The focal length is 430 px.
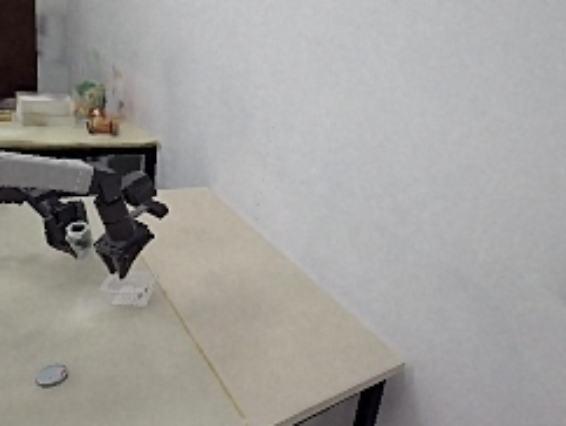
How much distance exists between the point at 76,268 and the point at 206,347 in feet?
1.622

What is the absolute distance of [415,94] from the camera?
968mm

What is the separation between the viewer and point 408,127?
100.0cm

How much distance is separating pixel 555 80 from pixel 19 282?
133.6 centimetres

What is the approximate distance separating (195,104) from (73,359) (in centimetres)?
135.4

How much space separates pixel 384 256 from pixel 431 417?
0.399 m

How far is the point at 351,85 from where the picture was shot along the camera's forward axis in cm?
115.6

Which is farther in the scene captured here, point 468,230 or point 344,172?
point 344,172

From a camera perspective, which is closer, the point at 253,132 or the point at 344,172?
the point at 344,172

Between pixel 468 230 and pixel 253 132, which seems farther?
pixel 253 132

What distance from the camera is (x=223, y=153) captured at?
6.249 ft

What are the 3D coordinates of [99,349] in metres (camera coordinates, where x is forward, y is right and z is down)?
(1.065, -0.374, 0.283)

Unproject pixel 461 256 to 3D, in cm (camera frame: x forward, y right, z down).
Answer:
(91.5, 40.3, 9.2)

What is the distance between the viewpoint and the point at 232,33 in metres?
1.723

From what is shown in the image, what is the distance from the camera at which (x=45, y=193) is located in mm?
1181

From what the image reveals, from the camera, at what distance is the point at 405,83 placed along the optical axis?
0.988 metres

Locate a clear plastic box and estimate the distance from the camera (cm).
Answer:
[141,282], 127.8 cm

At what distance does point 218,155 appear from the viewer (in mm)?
1947
